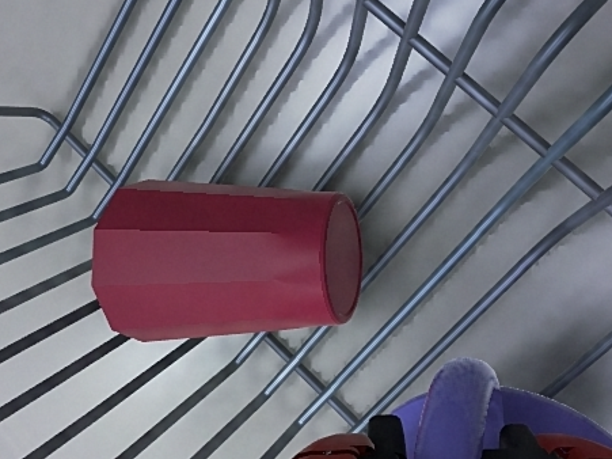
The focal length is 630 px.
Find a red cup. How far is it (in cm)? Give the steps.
Location: (240, 269)
Edges: (92, 260), (362, 260)
Size in the image = 362 - 92 = 270 px
Physical size ≈ 6.3 cm
Depth = focal length · physical size / size in the image = 630 · 6.3 / 270 = 14.7 cm
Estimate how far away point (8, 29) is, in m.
0.200
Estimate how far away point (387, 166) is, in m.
0.159
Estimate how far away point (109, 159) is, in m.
0.195
